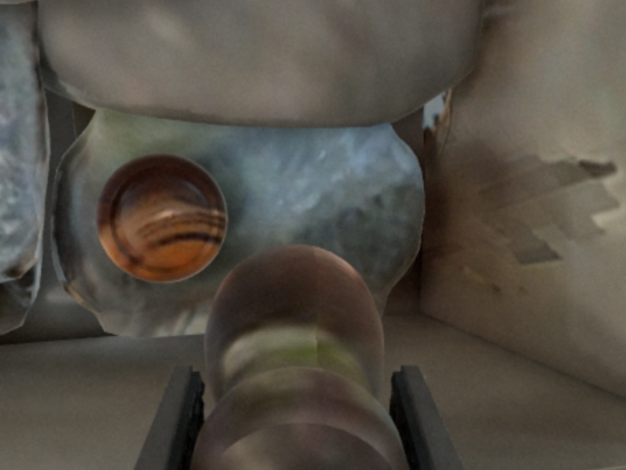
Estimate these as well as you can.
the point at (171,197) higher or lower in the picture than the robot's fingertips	higher
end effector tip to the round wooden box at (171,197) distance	0.205 m
